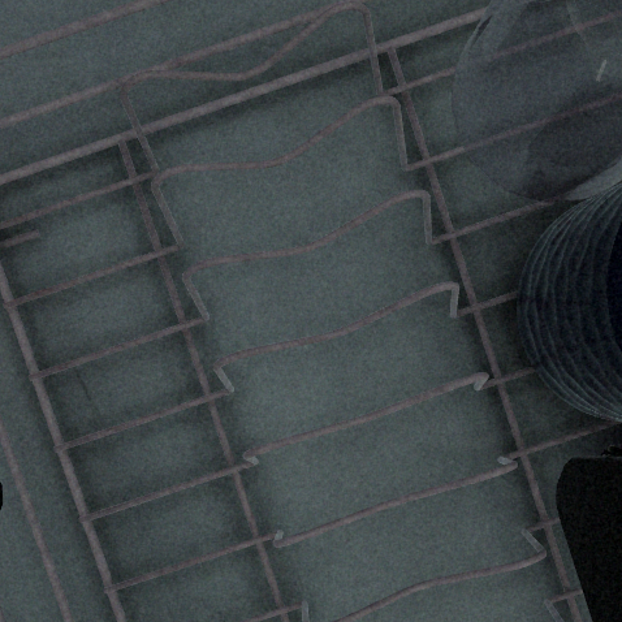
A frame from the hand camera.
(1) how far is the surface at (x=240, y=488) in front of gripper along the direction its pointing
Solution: 4.2 inches
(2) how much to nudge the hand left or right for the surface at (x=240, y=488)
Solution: 1.1 inches left
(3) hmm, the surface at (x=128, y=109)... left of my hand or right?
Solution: left
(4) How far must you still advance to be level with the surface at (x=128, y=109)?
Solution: 6.3 inches
